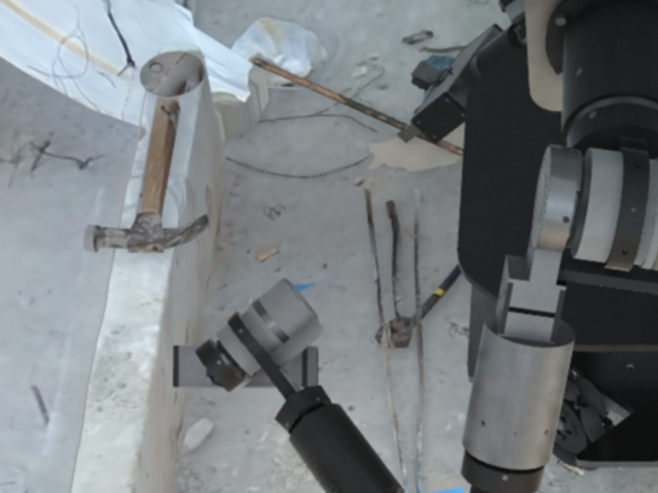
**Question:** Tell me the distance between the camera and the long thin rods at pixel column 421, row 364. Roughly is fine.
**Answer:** 12 ft

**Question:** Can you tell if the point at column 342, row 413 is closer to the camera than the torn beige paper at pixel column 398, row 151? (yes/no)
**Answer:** Yes

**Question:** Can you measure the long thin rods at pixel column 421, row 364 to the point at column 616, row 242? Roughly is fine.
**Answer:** 3 ft

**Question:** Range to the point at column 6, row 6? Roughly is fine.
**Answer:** 13 ft

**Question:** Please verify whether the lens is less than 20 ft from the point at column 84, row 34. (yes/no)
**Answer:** Yes

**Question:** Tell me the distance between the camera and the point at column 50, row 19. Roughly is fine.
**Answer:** 13 ft

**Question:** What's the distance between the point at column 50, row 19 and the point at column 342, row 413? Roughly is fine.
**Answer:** 4 ft

